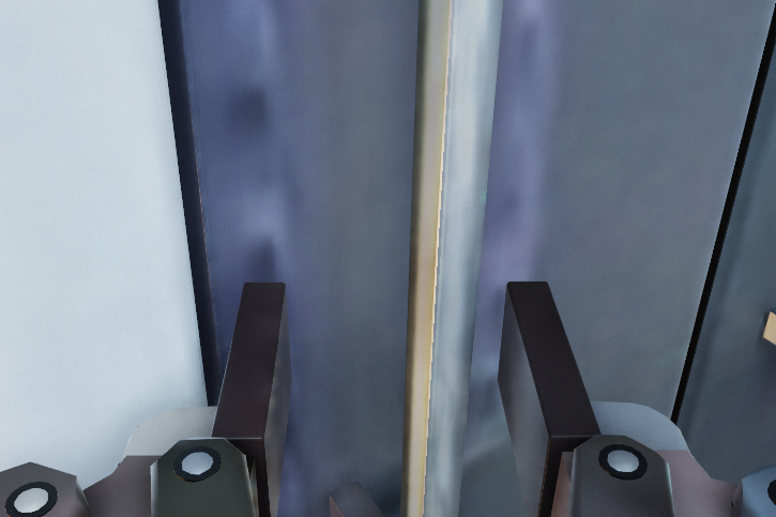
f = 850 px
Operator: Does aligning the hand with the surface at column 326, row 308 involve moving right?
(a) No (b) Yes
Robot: a
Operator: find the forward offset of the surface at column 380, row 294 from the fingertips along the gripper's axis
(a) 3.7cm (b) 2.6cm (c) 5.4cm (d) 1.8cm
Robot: a
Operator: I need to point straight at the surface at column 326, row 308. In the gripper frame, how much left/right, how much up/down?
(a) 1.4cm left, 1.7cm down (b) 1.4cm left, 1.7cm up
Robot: a
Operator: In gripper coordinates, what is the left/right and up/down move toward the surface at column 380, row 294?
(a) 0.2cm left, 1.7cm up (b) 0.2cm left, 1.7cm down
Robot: b
